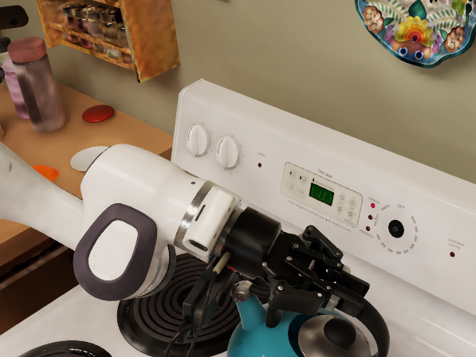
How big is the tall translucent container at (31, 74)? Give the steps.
Actual size: about 21.6 cm
Opposite edges: (23, 37), (50, 132)
Size in pixels = sqrt((50 - 23)^2 + (132 - 37)^2) = 99 px
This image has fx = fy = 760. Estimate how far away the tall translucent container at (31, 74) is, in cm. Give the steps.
Depth = focal length * actual size / size in pixels = 760 * 21.6 / 99 = 165.8 cm
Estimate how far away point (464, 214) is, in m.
0.97
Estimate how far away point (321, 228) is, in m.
1.13
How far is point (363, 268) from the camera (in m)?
1.20
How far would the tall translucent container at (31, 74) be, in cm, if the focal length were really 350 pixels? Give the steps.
Depth = focal length * actual size / size in pixels = 350 * 21.6 / 99 = 76.4 cm
